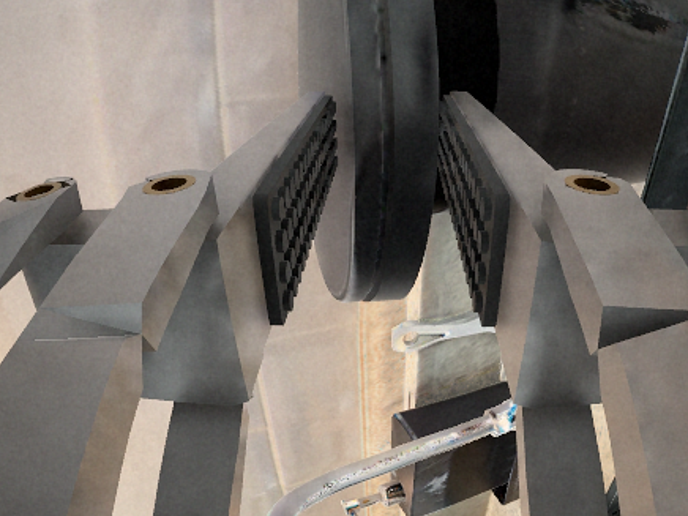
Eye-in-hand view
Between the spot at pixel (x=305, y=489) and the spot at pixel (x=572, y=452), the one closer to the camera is the spot at pixel (x=572, y=452).
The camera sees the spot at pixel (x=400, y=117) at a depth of 12 centimetres.
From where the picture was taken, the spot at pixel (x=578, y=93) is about 19 centimetres away.
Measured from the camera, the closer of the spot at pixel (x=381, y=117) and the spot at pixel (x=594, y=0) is the spot at pixel (x=381, y=117).
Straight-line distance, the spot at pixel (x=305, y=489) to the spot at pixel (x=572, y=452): 31 centimetres.
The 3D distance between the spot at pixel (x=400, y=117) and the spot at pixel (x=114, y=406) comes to 11 centimetres.
